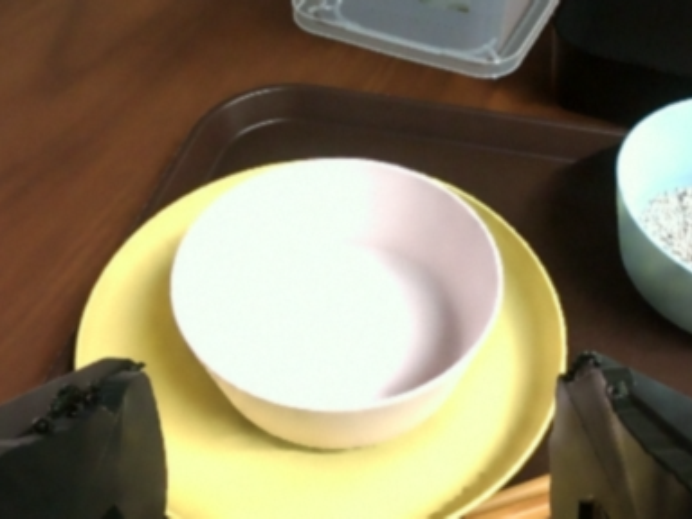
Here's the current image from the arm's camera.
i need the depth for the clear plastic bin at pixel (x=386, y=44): roughly 48.2 cm
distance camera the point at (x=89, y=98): roughly 47.4 cm
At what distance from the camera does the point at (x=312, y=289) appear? roughly 36.7 cm
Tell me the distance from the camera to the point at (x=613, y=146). roughly 41.8 cm
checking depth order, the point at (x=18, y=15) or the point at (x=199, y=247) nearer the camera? the point at (x=199, y=247)
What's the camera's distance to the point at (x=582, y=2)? roughly 48.4 cm
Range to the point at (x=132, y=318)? roughly 35.9 cm
